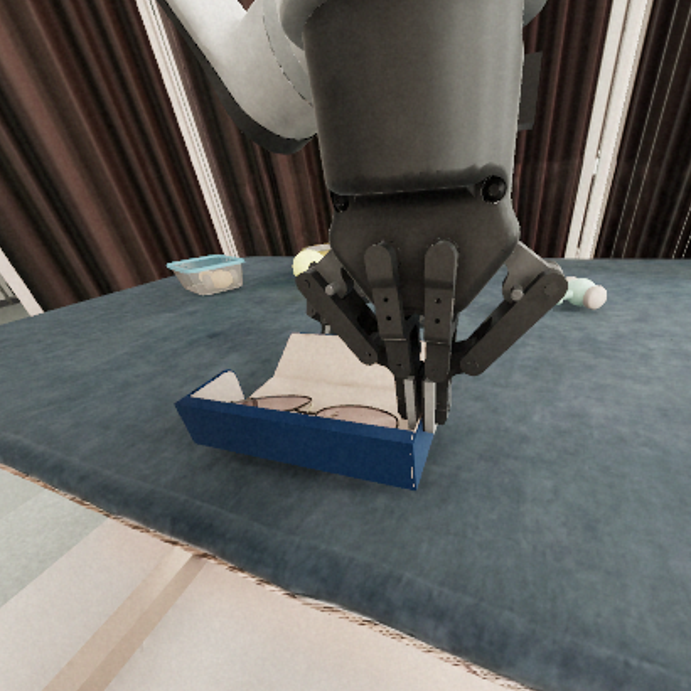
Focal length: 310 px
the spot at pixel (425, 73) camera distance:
8.8 cm
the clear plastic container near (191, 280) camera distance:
73.0 cm
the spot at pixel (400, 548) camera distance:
16.1 cm
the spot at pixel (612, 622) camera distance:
11.0 cm
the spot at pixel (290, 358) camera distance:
32.6 cm
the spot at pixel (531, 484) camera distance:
17.7 cm
